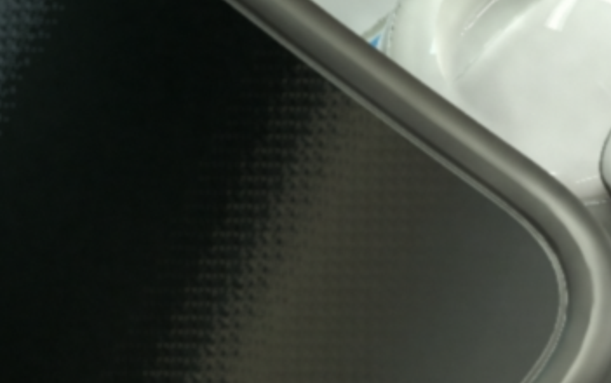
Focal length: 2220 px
What depth does the camera see pixel [197, 65] at? Give it in cm. Just the number. 40.5
Kindly provide the distance between pixel [16, 364] and pixel [32, 319]. Give it in cm. Just the number. 0.8
Compute the depth of pixel [159, 84] in camera coordinates. Give it in cm. Just the number. 40.4
How far off is pixel [16, 364] from whoever took this picture? Give it in cm. Just the number. 38.6
Straight-line distance, pixel [173, 161] to pixel [197, 65]? Give it in cm. Just the number. 1.9
How much is the distance from pixel [21, 68] to pixel [409, 181]? Give it in cm. Just the number. 7.6
